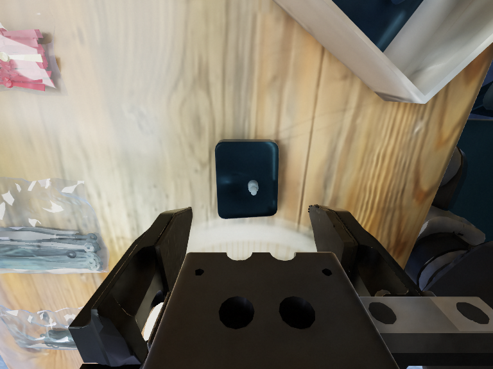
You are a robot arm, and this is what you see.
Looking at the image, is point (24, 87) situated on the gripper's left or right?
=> Left
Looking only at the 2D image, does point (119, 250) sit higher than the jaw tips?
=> No
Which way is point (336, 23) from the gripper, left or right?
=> Right
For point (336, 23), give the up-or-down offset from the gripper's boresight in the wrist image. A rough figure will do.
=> Up by 10 cm
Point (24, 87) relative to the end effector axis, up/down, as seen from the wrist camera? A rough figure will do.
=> Up by 7 cm
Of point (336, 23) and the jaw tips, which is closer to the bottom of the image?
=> The jaw tips
